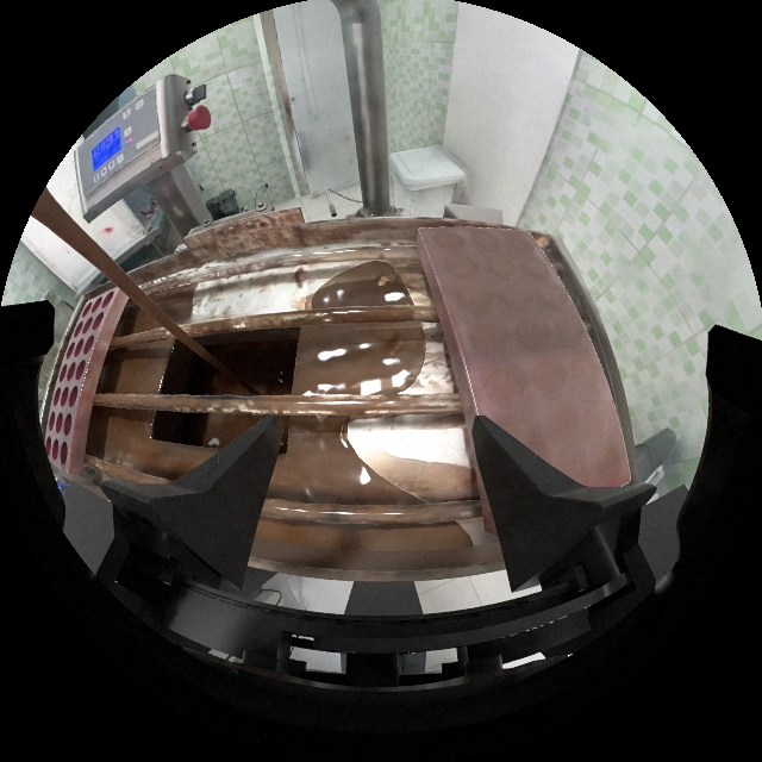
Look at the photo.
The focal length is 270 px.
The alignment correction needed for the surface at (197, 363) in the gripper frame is 31.4 cm left and 9.2 cm down.
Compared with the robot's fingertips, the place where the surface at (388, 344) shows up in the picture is higher.
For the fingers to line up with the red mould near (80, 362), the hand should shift 41.6 cm left.
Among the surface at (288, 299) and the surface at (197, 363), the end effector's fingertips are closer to the surface at (288, 299).
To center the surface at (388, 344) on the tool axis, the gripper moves 0.9 cm right and 2.3 cm down.
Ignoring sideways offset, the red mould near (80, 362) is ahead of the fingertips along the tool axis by 9.5 cm.
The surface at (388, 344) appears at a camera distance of 25.5 cm.
